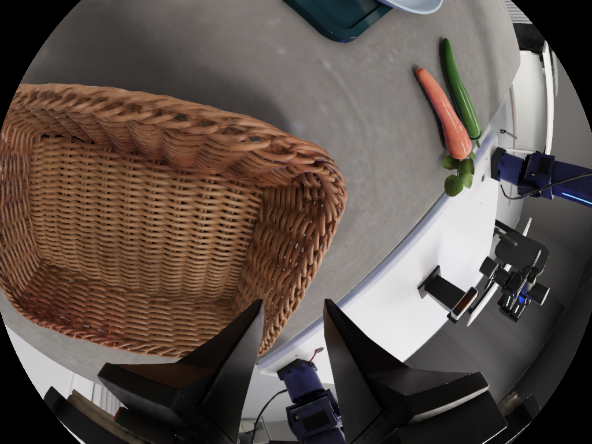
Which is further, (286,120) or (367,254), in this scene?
(367,254)

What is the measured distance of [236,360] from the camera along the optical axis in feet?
0.213

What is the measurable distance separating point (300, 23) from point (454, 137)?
0.218m

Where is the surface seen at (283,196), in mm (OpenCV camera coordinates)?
(-9, -18, 150)

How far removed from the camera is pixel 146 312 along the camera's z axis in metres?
0.150

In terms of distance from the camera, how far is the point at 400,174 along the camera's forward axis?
226mm

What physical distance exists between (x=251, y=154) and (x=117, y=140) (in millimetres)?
87

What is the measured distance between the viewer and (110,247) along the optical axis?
13.0 cm

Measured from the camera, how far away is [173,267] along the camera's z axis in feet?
0.519

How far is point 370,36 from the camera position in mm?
140

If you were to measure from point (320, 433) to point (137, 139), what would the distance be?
364 mm

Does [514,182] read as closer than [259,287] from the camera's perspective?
No

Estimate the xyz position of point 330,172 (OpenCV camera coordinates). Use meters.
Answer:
(0.020, -0.028, 0.118)

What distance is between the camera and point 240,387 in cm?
6.6

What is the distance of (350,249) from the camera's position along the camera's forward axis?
9.71 inches

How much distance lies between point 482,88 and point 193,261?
1.651 ft

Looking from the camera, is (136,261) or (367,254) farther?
(367,254)
